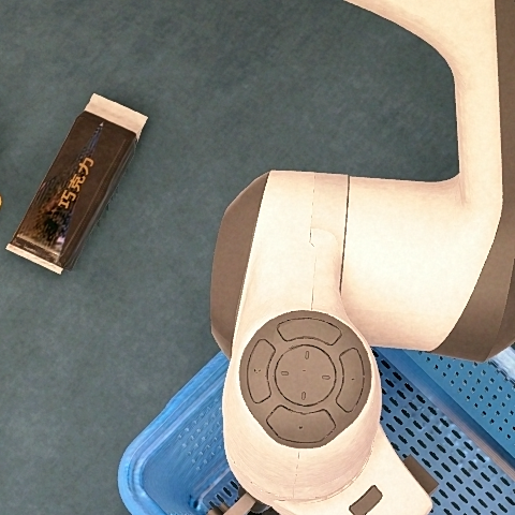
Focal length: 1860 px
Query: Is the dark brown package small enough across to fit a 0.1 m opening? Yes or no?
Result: Yes.
